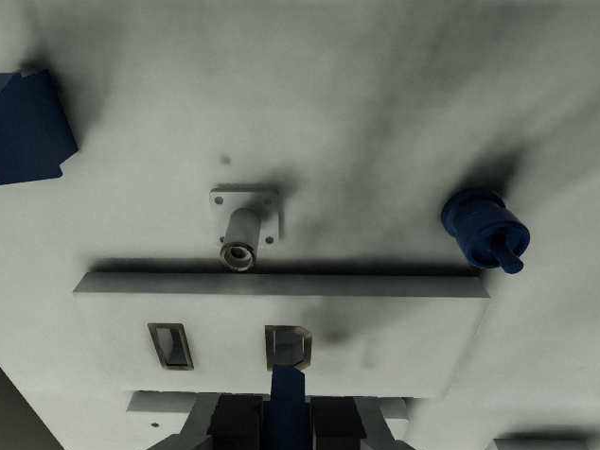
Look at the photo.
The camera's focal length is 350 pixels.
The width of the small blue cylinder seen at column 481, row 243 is 13 mm.
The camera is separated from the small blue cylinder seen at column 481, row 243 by 78 mm.
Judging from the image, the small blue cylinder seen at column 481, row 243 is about 23 mm long.
